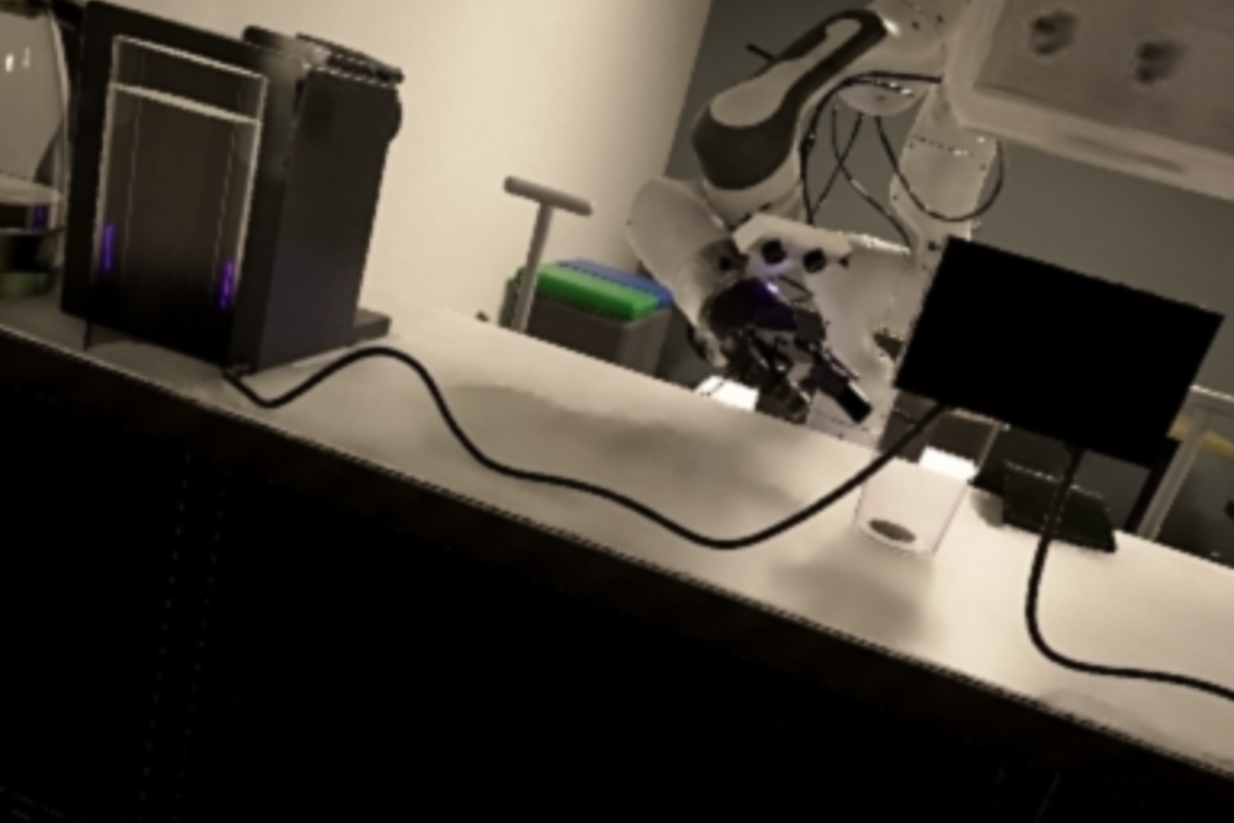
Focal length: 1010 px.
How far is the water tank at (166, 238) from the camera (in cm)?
68.4
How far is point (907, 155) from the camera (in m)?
1.310
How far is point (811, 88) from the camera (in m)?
0.961
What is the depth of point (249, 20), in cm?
156.5
